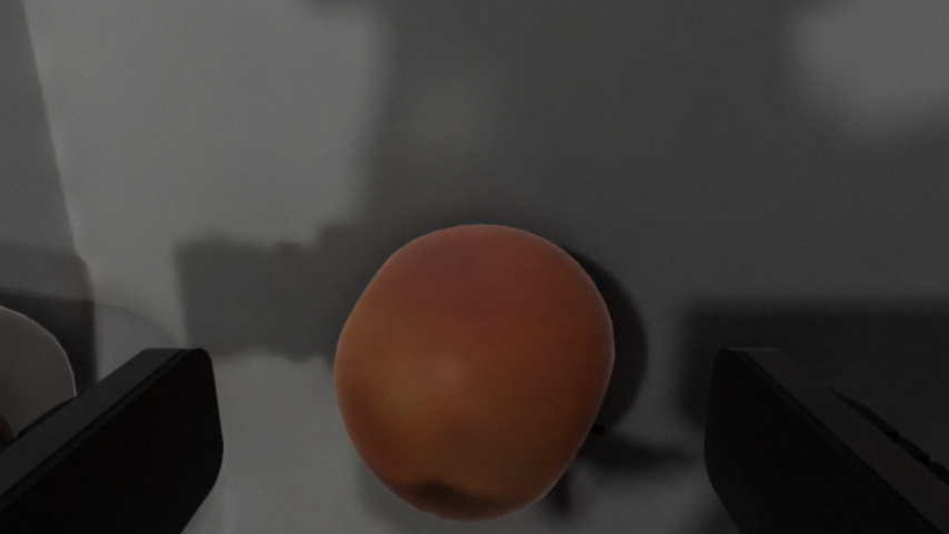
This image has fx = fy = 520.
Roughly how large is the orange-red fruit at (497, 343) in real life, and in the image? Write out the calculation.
Physical span ≈ 4.2 cm
Endpoints: (372, 475), (576, 262)
Span in pixels = √((576 - 372)² + (475 - 262)²) = 295 px
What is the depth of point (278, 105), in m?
0.101
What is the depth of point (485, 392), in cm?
6.5
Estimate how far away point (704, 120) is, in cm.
10.1
